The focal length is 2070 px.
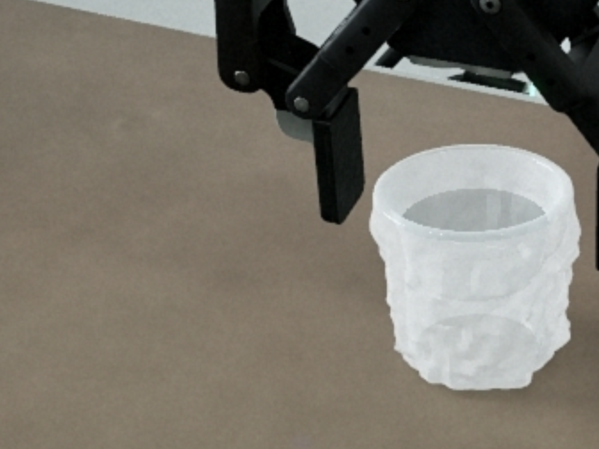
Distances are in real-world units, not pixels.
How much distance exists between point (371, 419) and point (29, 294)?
0.133 m

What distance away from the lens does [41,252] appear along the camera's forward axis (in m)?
0.703

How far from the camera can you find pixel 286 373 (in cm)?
63.4

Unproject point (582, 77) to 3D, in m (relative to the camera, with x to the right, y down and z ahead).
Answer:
(0.076, -0.040, 0.557)

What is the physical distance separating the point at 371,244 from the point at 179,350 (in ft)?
0.291

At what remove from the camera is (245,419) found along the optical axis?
61.3 centimetres

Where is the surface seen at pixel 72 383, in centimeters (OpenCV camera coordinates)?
(-6.9, 4.9, 63.2)

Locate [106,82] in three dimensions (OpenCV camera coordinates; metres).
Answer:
(-0.076, -0.056, 0.819)

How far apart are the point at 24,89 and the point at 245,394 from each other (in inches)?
9.28

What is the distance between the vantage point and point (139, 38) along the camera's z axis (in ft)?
2.808

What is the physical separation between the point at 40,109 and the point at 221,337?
0.183 metres

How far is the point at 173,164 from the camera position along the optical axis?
75.7 cm

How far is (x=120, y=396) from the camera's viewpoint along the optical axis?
62.5cm

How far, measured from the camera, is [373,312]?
2.176 ft

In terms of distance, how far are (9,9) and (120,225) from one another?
0.199 metres

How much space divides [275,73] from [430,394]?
10.7 centimetres

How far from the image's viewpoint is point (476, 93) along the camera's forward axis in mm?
803

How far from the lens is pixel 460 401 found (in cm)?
61.7
